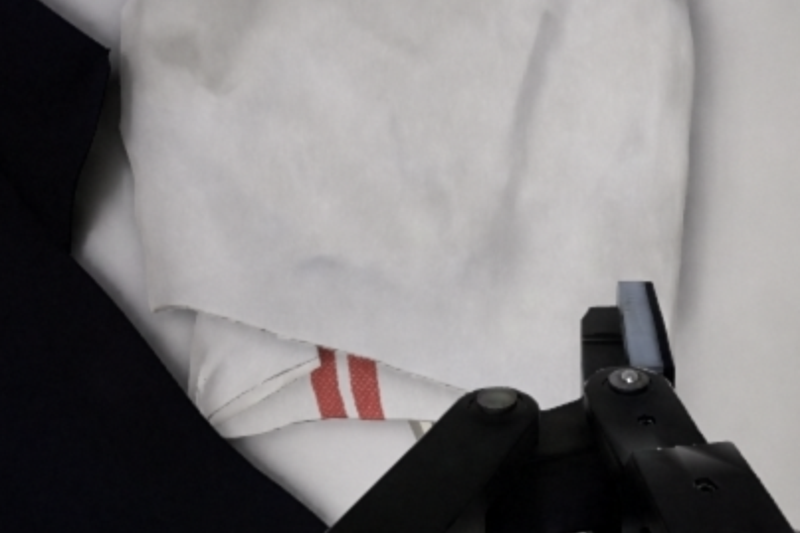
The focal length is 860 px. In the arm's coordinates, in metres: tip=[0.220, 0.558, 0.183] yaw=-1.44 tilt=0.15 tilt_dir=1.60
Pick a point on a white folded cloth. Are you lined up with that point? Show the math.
White folded cloth: pixel (515, 82)
Spot straight below the gripper: (722, 185)
Error right in the picture ≈ -0.061 m
Error up in the picture ≈ 0.031 m
Picture right, in the arm's axes = (cos(yaw), sin(yaw)) = (cos(-1.44), sin(-1.44)) = (0.130, -0.991)
Picture up, in the arm's axes = (-sin(yaw), cos(yaw)) = (0.991, 0.130)
Move = error right × picture right + error up × picture up = -0.061 × (0.130, -0.991) + 0.031 × (0.991, 0.130) = (0.023, 0.064) m
New position = tip + move = (0.220, 0.558) + (0.023, 0.064) = (0.243, 0.622) m
Distance to move = √(0.023² + 0.064²) = 0.068 m
Lined up (within 0.02 m)? 0.068 ≥ 0.02, so no
